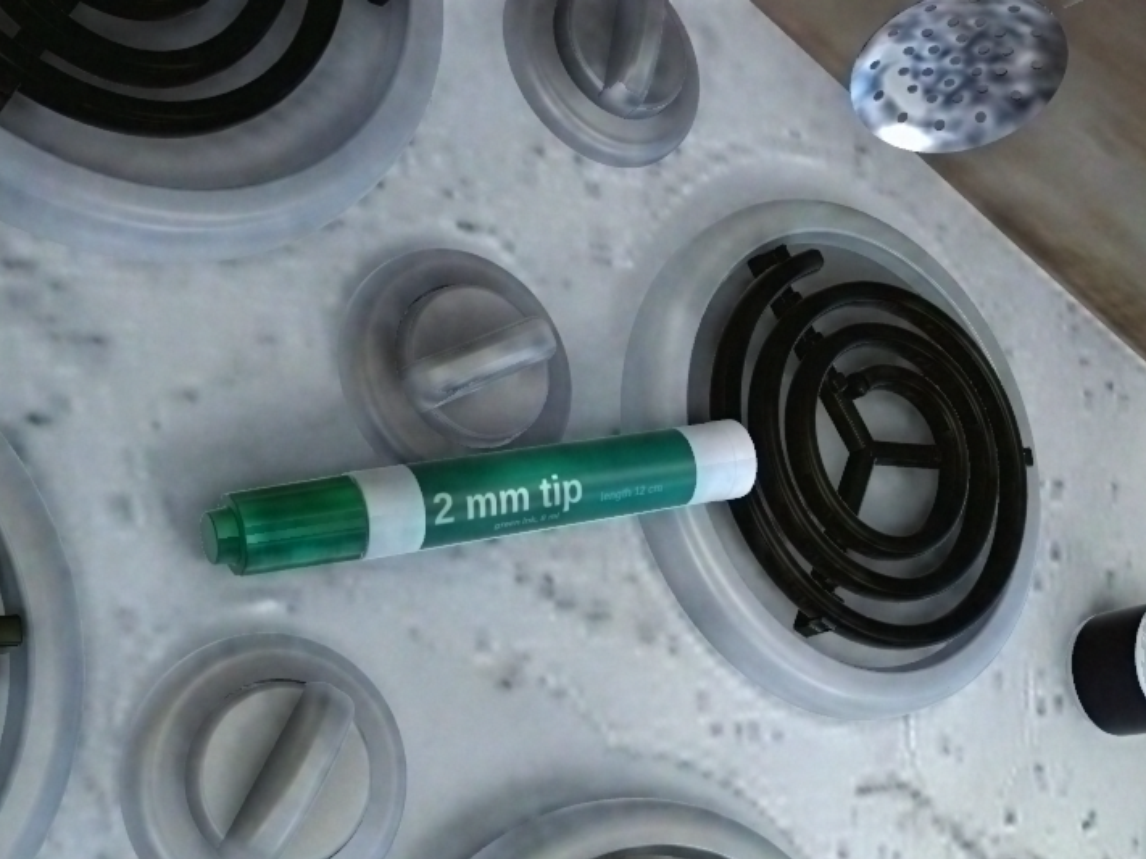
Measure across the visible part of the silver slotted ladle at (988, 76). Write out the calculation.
Actual span ≈ 4.9 cm
Endpoints: (851, 76), (1063, 76)
Span in pixels = 1063 - 851 = 212 px
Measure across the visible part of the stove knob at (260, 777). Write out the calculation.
Actual span ≈ 3.4 cm
Endpoints: (184, 777), (371, 777)
Span in pixels = 371 - 184 = 187 px
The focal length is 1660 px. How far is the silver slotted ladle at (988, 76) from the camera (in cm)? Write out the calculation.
Distance = focal length * actual span / span in pixels = 1660 * 4.9 / 212 = 38.4 cm
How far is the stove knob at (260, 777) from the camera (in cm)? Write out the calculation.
Distance = focal length * actual span / span in pixels = 1660 * 3.4 / 187 = 30.2 cm
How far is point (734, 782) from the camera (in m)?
0.380
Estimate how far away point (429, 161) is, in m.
0.362
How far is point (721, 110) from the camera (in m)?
0.421
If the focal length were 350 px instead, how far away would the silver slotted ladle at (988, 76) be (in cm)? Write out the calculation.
Distance = focal length * actual span / span in pixels = 350 * 4.9 / 212 = 8.1 cm
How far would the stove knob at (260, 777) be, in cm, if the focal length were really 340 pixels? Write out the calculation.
Distance = focal length * actual span / span in pixels = 340 * 3.4 / 187 = 6.2 cm
